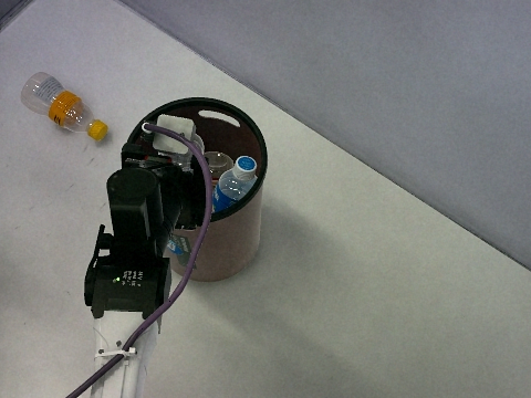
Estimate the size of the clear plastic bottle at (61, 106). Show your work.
Real size ~ 13.2 cm
Endpoints: (25, 83), (93, 126)
Size in the image = sqrt((93 - 25)**2 + (126 - 83)**2) = 80 px
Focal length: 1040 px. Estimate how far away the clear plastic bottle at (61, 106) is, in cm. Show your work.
Depth = focal length * real size / size in the image = 1040 * 13.2 / 80 = 171.6 cm
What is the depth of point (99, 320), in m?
1.091
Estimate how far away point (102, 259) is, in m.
1.151
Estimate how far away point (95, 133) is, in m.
1.697
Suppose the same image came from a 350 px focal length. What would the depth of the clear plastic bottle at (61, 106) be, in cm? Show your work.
Depth = focal length * real size / size in the image = 350 * 13.2 / 80 = 57.8 cm
